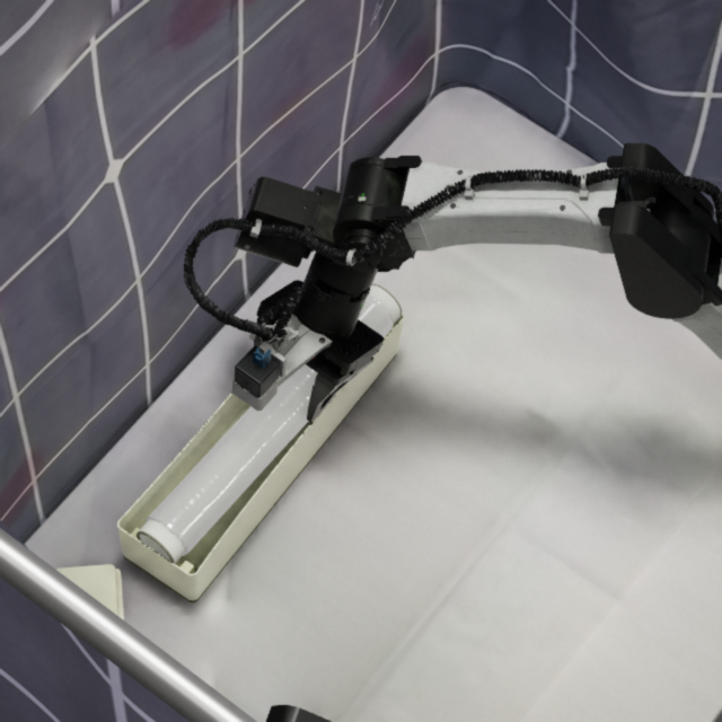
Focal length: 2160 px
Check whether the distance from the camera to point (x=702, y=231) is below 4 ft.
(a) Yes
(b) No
b
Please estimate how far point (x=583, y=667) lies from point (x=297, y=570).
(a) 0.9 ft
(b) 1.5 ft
a
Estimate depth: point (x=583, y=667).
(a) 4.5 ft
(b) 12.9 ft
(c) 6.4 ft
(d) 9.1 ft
c
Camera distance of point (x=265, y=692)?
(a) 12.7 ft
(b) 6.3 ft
b
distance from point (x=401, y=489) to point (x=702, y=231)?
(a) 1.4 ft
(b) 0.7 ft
a
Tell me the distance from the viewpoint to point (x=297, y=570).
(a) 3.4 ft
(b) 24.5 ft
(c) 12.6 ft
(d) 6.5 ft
d
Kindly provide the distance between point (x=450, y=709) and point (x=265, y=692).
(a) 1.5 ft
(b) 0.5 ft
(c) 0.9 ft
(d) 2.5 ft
b
